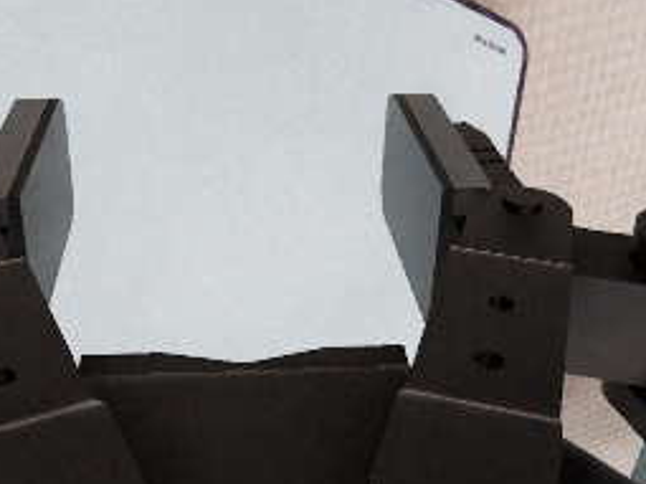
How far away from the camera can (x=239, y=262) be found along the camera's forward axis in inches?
13.67

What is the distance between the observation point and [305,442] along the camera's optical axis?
7.9cm

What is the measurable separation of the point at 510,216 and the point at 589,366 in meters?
0.021

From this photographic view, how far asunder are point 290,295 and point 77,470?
11.70 inches

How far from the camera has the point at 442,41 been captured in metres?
0.402

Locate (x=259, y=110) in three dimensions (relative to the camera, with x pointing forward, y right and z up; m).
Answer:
(0.351, -0.024, 0.049)

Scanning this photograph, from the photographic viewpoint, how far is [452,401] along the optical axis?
0.235 ft

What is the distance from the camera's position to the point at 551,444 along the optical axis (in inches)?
2.65

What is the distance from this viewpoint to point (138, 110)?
1.059 feet

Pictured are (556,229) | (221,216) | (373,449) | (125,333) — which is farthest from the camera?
(221,216)

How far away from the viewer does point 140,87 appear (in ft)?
1.061

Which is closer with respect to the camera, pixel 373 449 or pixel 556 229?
pixel 373 449

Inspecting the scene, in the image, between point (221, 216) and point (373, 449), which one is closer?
point (373, 449)

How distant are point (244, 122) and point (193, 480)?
0.280 m

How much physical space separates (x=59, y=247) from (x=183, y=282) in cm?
19.2

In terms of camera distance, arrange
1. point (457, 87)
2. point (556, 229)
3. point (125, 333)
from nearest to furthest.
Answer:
point (556, 229)
point (125, 333)
point (457, 87)

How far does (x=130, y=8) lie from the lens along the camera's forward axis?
0.321 meters

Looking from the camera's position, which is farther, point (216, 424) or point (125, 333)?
point (125, 333)

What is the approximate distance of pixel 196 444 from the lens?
0.078 metres

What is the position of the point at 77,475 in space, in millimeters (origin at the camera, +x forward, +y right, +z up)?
(63, -16, -15)

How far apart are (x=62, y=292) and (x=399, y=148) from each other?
7.54 inches

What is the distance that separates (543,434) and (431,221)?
6.1 centimetres

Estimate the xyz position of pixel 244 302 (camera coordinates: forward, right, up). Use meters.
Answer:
(0.349, -0.029, -0.022)
